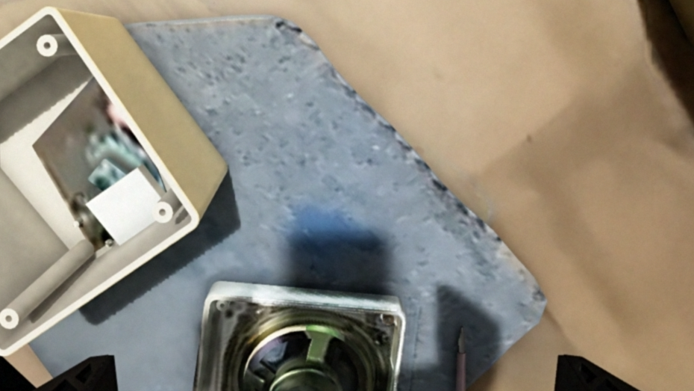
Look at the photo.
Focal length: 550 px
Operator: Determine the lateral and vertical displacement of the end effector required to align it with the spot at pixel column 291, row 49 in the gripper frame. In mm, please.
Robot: To center the spot at pixel column 291, row 49 on the tool axis, the gripper moves 22 millimeters left and 55 millimeters up.
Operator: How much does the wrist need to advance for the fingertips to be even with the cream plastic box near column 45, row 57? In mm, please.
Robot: Looks like 134 millimeters.
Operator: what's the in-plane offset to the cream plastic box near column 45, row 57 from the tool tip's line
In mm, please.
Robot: 126 millimeters left and 54 millimeters up should do it.
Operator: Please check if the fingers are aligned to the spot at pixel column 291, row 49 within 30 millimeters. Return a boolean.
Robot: false
